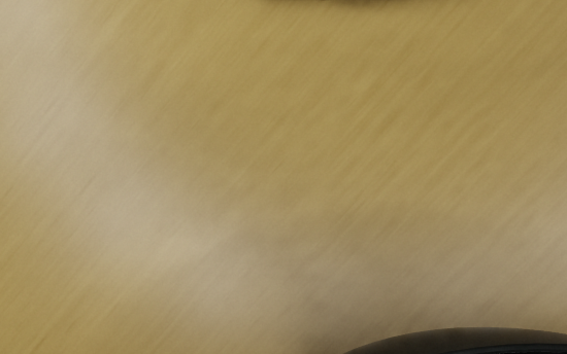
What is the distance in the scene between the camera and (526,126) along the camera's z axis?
0.188 m

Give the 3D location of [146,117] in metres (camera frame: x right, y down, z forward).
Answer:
(-0.043, -0.019, 0.183)

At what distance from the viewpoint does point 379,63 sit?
185 millimetres

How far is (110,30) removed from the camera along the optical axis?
0.181m

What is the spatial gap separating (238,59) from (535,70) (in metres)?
0.087

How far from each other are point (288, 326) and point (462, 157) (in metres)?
0.075

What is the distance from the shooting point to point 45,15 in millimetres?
180

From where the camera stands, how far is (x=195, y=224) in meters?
0.186

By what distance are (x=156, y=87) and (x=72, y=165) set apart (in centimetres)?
3.7

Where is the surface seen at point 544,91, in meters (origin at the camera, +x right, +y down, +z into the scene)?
(0.076, -0.025, 0.187)

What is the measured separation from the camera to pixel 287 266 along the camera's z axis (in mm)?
188

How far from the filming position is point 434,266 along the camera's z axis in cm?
19.0

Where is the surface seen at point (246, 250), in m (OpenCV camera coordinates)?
(-0.012, 0.024, 0.187)

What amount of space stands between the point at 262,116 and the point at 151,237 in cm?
5.2

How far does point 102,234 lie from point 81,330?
34 millimetres

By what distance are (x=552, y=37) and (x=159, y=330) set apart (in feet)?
0.488

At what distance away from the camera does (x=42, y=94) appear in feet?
0.596

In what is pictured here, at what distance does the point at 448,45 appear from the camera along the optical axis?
0.608 ft
